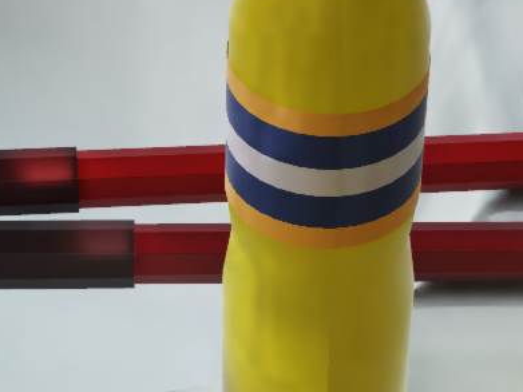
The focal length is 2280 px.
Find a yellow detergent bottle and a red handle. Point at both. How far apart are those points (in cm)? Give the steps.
Yellow detergent bottle: at (292, 130), depth ~ 67.5 cm
Red handle: at (506, 248), depth ~ 83.6 cm
Gap in the image plane ~ 8.1 cm
Depth gap = 83.6 - 67.5 = 16.1 cm
Distance = sqrt(gap in the image plane**2 + depth gap**2) = sqrt(8.1**2 + 16.1**2) = 18.0 cm
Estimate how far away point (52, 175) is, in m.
0.85
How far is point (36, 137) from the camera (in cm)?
117.3
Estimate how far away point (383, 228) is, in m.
0.70
